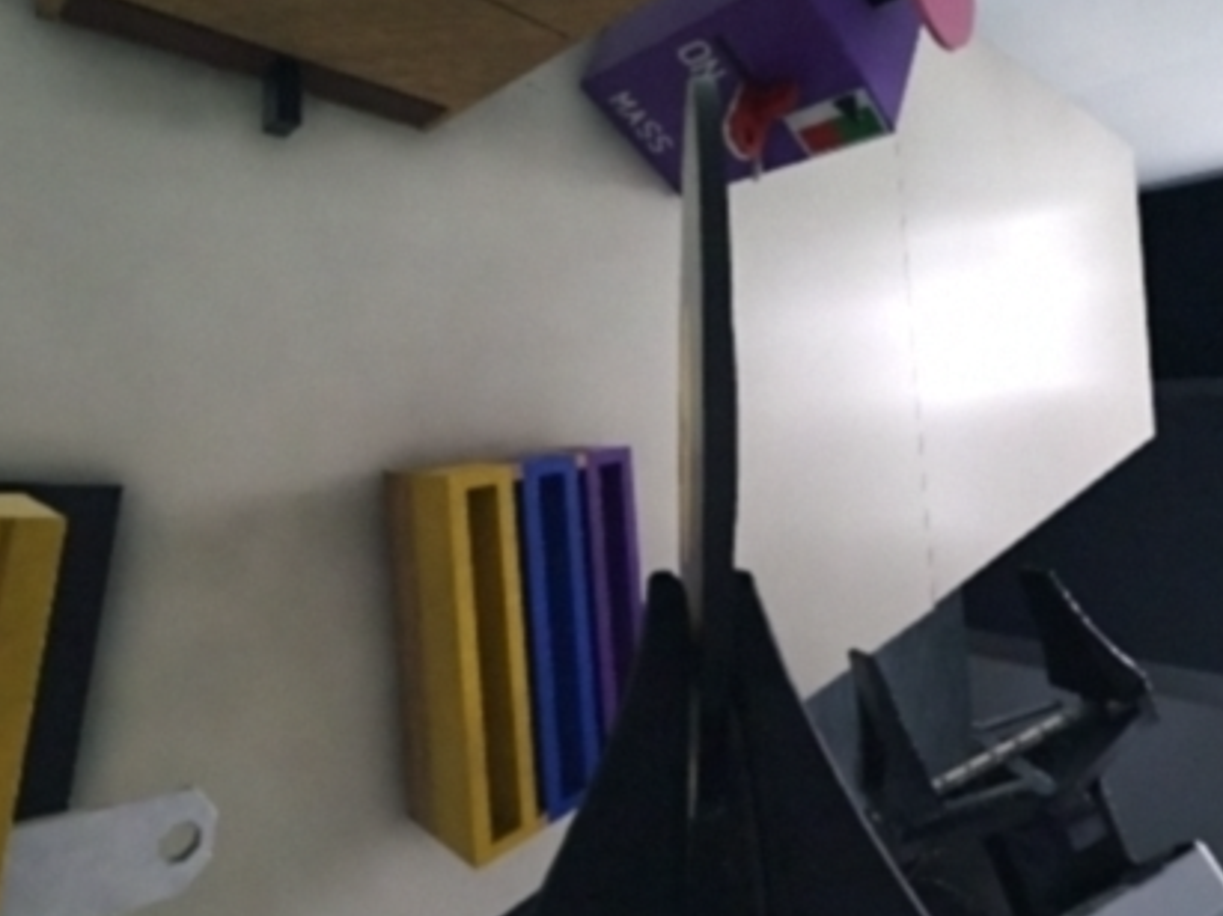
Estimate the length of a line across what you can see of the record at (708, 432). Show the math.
Actual size ≈ 11.4 cm
Opposite edges: (708, 78), (708, 817)
Size in pixels = 817 - 78 = 739 px
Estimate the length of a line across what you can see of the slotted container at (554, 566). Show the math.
Actual size ≈ 17.4 cm
Opposite edges: (506, 452), (534, 835)
Size in pixels = √((534 - 506)² + (835 - 452)²) = 384 px
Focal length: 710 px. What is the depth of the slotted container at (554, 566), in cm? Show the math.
Distance = focal length × actual size / size in pixels = 710 × 17.4 / 384 = 32.2 cm
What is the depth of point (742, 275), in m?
0.56
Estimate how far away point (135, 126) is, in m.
0.28
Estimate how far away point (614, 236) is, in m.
0.47
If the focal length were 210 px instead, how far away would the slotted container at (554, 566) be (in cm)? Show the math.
Distance = focal length × actual size / size in pixels = 210 × 17.4 / 384 = 9.5 cm
